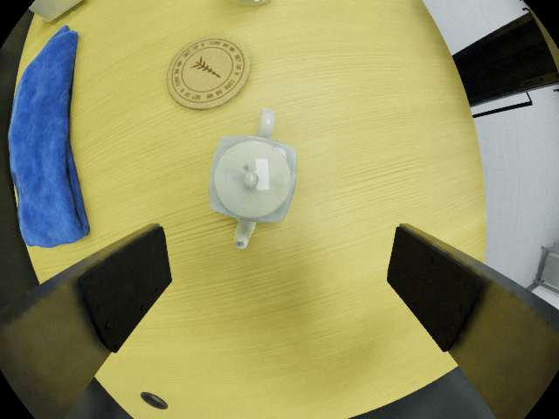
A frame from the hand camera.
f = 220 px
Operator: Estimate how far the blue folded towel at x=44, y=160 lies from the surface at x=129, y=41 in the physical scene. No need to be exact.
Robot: 20 cm.
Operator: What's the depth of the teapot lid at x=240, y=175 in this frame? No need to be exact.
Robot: 15 cm.
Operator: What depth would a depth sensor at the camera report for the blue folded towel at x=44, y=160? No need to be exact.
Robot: 18 cm.
